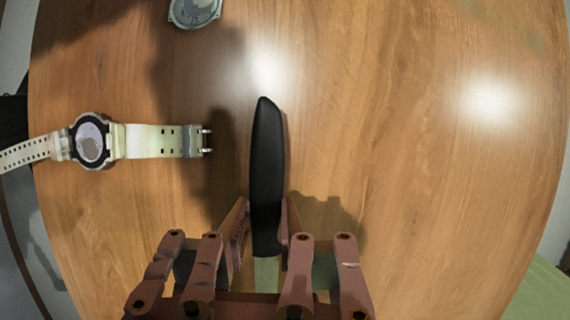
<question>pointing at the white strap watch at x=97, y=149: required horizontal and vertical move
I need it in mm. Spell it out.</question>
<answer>one hundred forty-seven millimetres left, then forty-four millimetres up</answer>
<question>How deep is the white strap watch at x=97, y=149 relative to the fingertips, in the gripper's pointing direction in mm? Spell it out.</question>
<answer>fifteen millimetres</answer>
